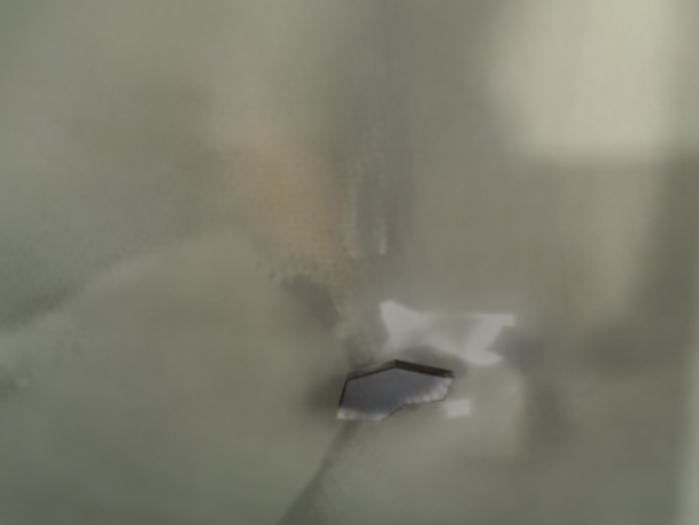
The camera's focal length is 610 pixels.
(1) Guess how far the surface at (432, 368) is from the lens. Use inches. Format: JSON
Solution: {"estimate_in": 3.7}
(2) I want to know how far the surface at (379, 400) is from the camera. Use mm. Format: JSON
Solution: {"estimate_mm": 92}
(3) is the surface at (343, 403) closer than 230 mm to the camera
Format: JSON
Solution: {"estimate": true}
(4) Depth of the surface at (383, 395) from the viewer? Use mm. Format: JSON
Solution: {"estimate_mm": 92}
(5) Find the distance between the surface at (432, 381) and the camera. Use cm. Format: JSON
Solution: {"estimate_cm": 9.1}
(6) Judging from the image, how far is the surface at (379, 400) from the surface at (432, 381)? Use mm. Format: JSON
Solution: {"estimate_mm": 9}
